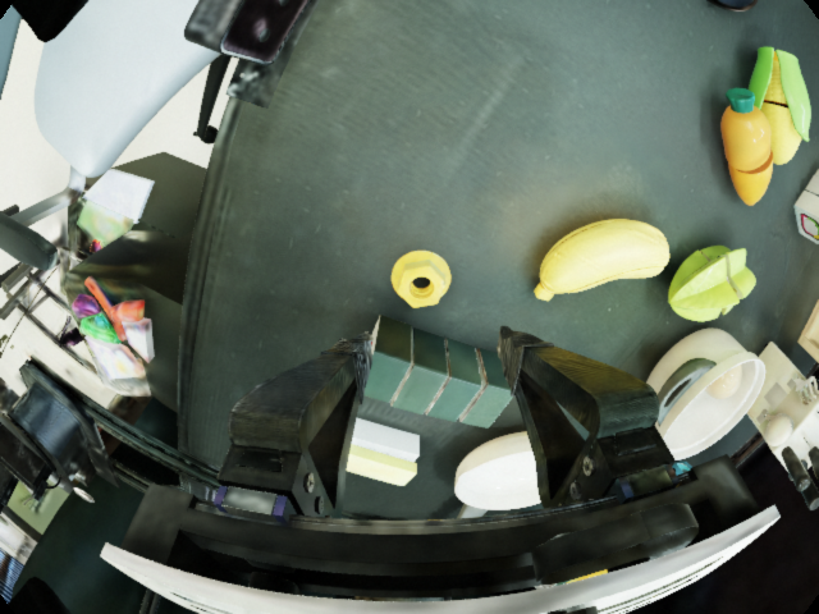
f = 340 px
How far do the fingertips need to slide left or right to match up with the yellow banana toy at [575, 257]? Report lengths in inches. Count right as positive.
Answer:
+2.9
Which is closer to the end-of-arm tool, the orange carrot toy at [744, 140] or the yellow nut at [440, 269]?
Answer:
yellow nut
up or down in the picture so the gripper points at the yellow banana toy at [575, 257]
Answer:
up
How far do the arm's fingertips sit from the point at [397, 220]? Report lengths in inches.
Answer:
2.7
